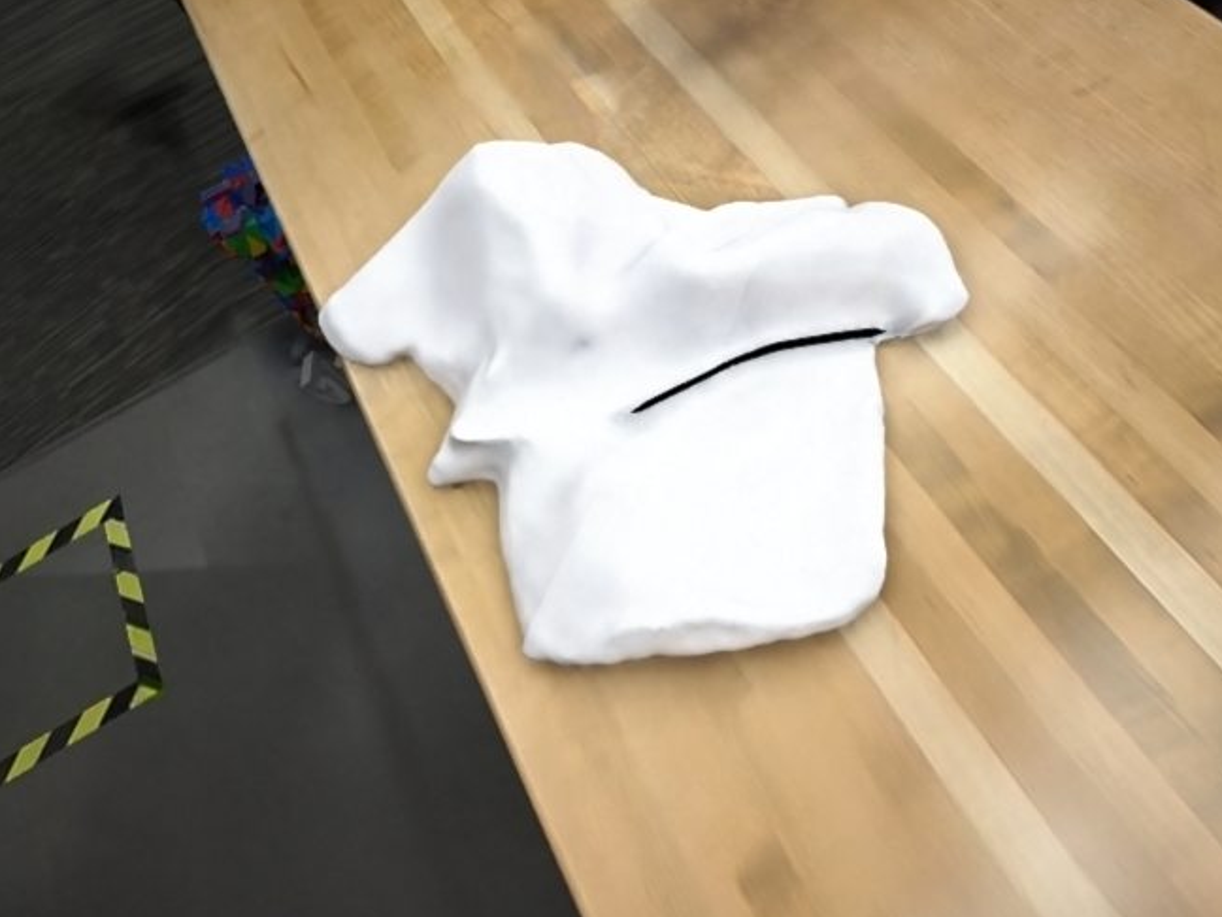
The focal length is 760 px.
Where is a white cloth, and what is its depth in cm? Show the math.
Pixel: (574, 368)
Edges: (575, 664), (664, 200)
Apparent size = √((664 − 575)² + (664 − 200)²) = 472 px
Real size ≈ 27.0 cm
Distance from the camera = focal length × real size ÷ apparent size = 760 × 27.0 ÷ 472 = 43.5 cm
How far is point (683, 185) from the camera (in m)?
0.516
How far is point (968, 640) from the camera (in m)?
0.370
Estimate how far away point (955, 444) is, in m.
0.409
